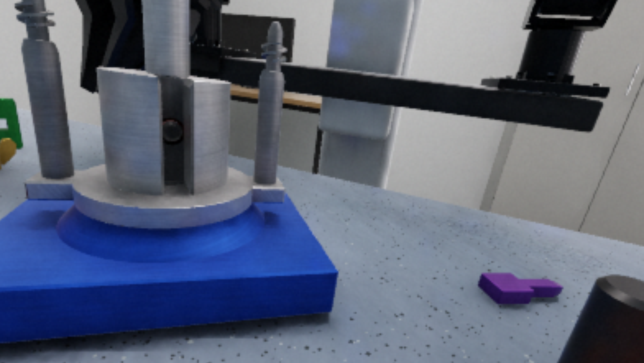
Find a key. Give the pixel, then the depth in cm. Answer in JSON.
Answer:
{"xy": [495, 284], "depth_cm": 17.9}

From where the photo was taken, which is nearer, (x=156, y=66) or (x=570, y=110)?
(x=156, y=66)

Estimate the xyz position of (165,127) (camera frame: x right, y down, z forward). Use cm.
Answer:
(-6.8, -2.3, 15.2)

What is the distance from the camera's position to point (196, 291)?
0.126 metres

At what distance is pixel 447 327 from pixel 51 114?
194mm

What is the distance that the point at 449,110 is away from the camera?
1.532 ft

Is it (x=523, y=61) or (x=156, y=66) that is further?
(x=523, y=61)

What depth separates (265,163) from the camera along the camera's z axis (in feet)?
0.576

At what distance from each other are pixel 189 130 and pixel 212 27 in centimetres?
46.3

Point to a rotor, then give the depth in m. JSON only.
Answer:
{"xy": [168, 59], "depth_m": 0.147}

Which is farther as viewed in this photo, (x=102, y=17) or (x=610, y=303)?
(x=102, y=17)

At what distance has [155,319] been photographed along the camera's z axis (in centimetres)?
12.4

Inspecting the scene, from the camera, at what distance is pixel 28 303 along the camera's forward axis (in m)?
0.108

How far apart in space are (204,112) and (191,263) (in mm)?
62

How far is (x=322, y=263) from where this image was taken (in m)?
0.147

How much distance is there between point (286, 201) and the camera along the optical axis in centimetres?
21.8

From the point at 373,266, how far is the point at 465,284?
53mm

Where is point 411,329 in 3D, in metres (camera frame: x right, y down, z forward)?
(0.040, 0.067, 0.150)

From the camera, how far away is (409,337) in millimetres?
144
